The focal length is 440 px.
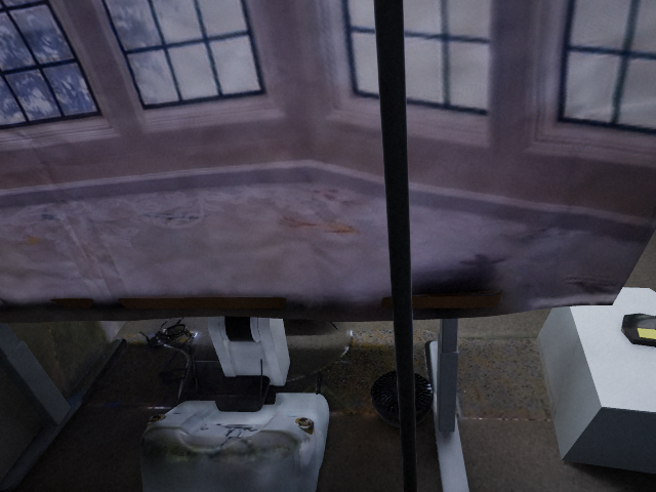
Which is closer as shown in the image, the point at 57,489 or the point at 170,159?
the point at 170,159

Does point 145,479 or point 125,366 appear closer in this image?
point 145,479

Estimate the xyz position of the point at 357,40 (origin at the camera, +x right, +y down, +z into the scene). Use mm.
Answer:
(34, -236, 502)

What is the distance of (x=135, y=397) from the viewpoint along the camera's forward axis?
5.531 feet

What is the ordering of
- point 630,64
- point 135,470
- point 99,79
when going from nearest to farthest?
1. point 630,64
2. point 99,79
3. point 135,470

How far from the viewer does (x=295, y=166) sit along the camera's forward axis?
0.585m

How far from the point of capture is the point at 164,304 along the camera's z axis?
0.747m

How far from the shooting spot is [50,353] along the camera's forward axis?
1640mm

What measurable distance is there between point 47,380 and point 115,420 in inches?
10.77

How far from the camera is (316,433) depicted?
1.353 meters

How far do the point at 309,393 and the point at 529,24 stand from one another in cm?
140.3

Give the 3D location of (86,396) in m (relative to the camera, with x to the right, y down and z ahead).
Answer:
(-0.940, 0.585, 1.702)

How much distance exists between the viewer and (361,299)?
2.226ft

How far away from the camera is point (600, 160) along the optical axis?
1.771 feet

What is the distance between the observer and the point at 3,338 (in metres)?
1.382

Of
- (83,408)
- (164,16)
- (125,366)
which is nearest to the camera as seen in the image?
(164,16)

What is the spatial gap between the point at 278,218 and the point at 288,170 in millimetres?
77

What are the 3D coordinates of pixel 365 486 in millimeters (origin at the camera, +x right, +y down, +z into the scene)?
(111, 711, 1292)

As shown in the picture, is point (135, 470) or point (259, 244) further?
point (135, 470)

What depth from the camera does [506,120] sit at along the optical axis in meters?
0.509

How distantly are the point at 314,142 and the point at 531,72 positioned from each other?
10.37 inches

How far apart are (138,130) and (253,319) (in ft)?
3.177

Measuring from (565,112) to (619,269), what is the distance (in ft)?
0.872
